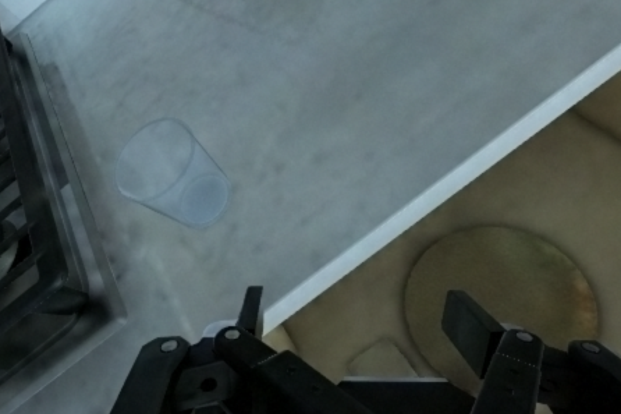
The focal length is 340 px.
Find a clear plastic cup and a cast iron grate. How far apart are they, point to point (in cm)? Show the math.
Clear plastic cup: pixel (153, 158), depth ~ 27.3 cm
Cast iron grate: pixel (17, 133), depth ~ 33.6 cm
Gap in the image plane ~ 16.9 cm
Depth gap = 33.6 - 27.3 = 6.3 cm
Total distance = sqrt(gap in the image plane**2 + depth gap**2) = sqrt(16.9**2 + 6.3**2) = 18.0 cm
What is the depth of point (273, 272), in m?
0.252
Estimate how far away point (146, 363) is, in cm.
9.6
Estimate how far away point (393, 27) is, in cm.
29.3
